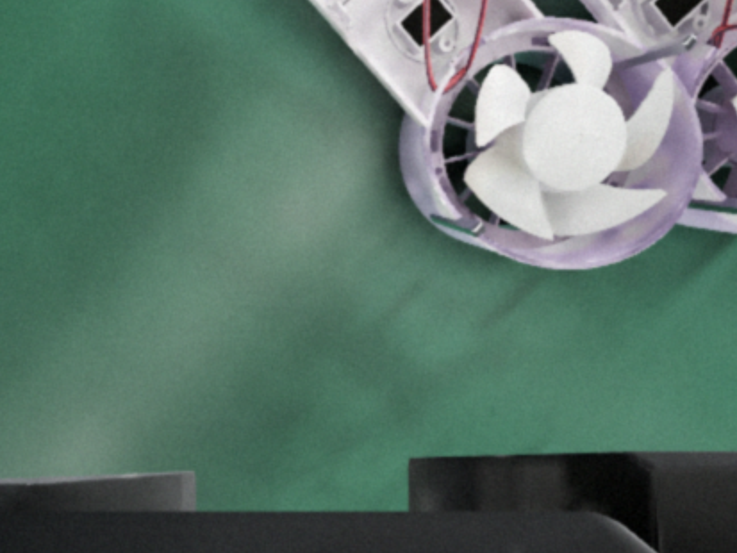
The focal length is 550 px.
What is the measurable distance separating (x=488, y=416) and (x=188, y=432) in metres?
0.102

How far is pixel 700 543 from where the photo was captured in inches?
2.02

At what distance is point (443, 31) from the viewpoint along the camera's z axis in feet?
0.512

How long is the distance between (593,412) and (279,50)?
15.9 cm

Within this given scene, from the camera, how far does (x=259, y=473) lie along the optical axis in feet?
0.624

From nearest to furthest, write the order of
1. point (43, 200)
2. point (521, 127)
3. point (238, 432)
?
1. point (521, 127)
2. point (43, 200)
3. point (238, 432)

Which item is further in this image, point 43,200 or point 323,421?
point 323,421

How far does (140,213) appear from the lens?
0.166 meters

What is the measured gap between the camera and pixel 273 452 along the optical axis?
7.46 inches

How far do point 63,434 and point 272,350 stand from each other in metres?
0.076

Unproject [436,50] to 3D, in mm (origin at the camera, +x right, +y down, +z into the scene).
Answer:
(18, -63, 155)

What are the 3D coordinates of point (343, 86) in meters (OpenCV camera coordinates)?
(-0.009, -0.059, 0.170)

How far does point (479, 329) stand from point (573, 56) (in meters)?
0.091

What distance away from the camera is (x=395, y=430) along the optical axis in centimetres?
19.5

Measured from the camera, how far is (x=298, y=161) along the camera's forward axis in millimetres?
172

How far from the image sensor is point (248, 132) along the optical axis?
0.168 meters

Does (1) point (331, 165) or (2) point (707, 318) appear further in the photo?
(2) point (707, 318)

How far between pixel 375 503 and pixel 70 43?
7.13 inches

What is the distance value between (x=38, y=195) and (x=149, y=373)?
0.068 metres

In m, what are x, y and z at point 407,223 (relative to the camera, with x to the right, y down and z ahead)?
(0.011, -0.017, 0.182)

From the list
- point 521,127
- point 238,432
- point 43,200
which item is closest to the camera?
point 521,127

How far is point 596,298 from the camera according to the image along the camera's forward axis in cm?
19.7
